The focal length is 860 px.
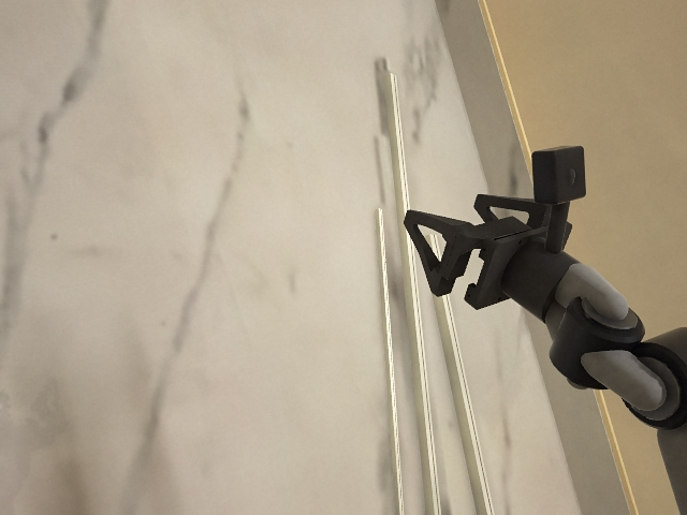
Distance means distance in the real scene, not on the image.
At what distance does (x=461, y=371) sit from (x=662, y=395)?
0.785 metres

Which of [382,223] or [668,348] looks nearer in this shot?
[668,348]

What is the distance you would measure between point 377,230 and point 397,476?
0.383m

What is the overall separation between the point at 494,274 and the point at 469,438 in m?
0.705

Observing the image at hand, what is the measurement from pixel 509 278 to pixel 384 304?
616 mm

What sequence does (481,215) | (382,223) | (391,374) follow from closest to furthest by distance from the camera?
(481,215), (391,374), (382,223)

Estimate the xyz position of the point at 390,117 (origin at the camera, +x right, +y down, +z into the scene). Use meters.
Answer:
(0.080, -0.240, 1.474)

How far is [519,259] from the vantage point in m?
0.697

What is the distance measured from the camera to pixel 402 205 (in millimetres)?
1410

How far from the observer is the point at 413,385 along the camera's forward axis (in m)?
1.312

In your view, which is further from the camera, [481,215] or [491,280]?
[481,215]

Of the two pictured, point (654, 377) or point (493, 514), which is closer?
point (654, 377)

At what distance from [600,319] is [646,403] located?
67 millimetres

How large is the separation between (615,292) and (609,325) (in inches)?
1.08

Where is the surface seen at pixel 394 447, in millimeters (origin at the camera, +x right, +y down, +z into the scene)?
(73, 272, 1231)

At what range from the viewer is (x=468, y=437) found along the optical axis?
134.7 cm

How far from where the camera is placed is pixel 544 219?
2.502 feet

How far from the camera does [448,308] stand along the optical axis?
140.2 cm

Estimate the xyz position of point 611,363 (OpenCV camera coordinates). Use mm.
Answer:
(190, 75, 611)

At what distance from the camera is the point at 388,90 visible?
4.896 ft

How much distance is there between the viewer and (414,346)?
1.327 meters

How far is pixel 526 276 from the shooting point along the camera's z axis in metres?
0.690

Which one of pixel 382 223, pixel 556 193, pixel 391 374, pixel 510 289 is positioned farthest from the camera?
pixel 382 223
